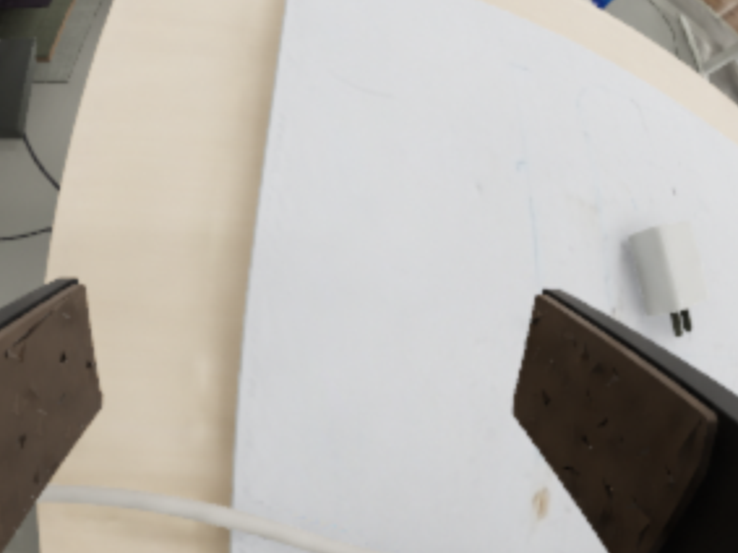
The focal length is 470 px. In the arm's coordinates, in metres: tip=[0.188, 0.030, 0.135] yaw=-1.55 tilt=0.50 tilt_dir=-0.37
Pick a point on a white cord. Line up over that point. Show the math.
White cord: at (95, 496)
Going straight down, the gripper lands at: (253, 364)
Offset right in the image ≈ -0.059 m
Offset up in the image ≈ -0.053 m
Image right, in the arm's axes = (cos(yaw), sin(yaw)) = (cos(-1.55), sin(-1.55)) = (0.021, -1.000)
Image up, in the arm's axes = (-sin(yaw), cos(yaw)) = (1.000, 0.021)
Move = offset right * image right + offset up * image up = -0.059 * (0.021, -1.000) + (-0.053) * (1.000, 0.021) = (-0.054, 0.058) m
Target = tip + move = (0.188, 0.030) + (-0.054, 0.058) = (0.134, 0.088) m
Distance to move = sqrt((-0.054)^2 + 0.058^2) = 0.079 m
Lined up already (within 0.02 m)? 0.079 >= 0.02, so no
